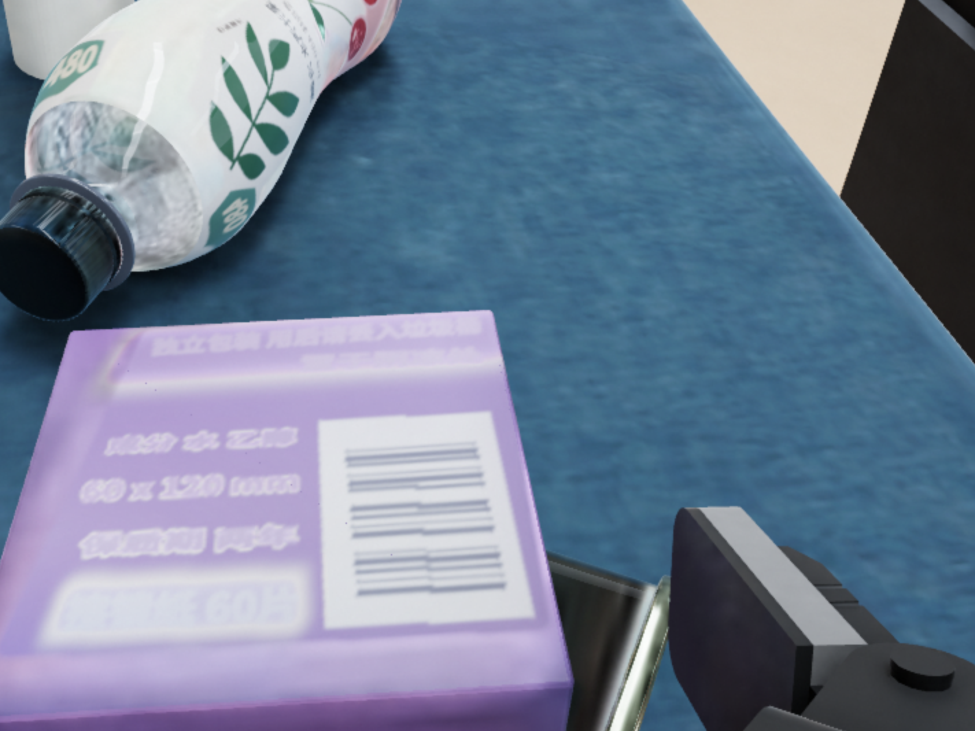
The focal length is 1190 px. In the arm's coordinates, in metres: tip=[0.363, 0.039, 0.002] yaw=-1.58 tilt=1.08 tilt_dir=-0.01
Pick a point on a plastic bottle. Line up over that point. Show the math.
Plastic bottle: pixel (192, 128)
Where the gripper would land: (326, 597)
Error right in the picture ≈ -0.033 m
Error up in the picture ≈ 0.168 m
Picture right, in the arm's axes = (cos(yaw), sin(yaw)) = (cos(-1.58), sin(-1.58)) = (-0.009, -1.000)
Picture up, in the arm's axes = (-sin(yaw), cos(yaw)) = (1.000, -0.009)
Move = error right × picture right + error up × picture up = -0.033 × (-0.009, -1.000) + 0.168 × (1.000, -0.009) = (0.168, 0.031) m
New position = tip + move = (0.363, 0.039) + (0.168, 0.031) = (0.531, 0.070) m
Distance to move = √(0.168² + 0.031²) = 0.171 m
Already lined up (within 0.02 m)? 0.171 ≥ 0.02, so no
